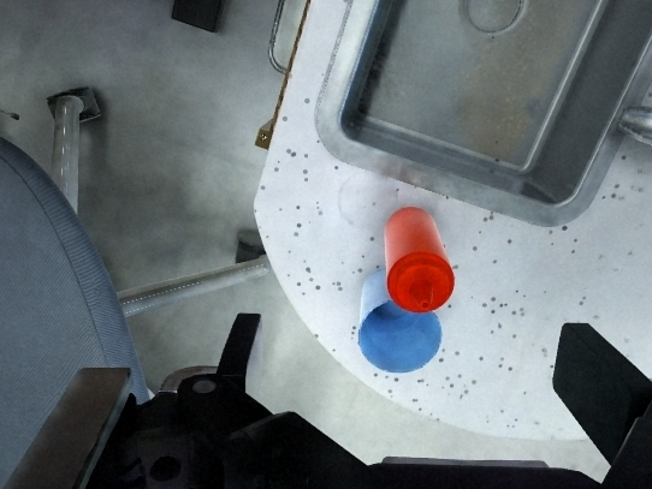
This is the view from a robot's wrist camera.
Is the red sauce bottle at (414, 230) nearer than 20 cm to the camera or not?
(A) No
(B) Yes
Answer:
A
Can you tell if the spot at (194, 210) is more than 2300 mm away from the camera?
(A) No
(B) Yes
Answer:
A
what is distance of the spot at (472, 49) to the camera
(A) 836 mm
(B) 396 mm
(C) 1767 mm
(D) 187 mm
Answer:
B
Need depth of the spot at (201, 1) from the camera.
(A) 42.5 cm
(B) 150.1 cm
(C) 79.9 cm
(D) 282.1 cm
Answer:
C
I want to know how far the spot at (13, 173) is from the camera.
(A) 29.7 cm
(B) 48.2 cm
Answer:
B
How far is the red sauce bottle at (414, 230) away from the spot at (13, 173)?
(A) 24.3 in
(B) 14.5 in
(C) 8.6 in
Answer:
B
